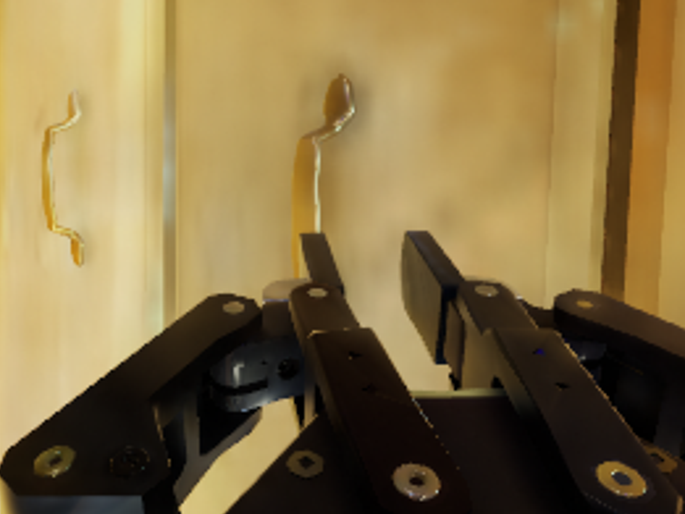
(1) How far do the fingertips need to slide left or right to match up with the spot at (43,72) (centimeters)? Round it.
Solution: left: 21 cm
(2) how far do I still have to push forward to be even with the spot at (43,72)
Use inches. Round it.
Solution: 13 in
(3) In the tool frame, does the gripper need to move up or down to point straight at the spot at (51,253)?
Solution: down
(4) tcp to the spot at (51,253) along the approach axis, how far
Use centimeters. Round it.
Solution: 29 cm
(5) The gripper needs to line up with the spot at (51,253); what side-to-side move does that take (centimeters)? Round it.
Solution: left: 21 cm
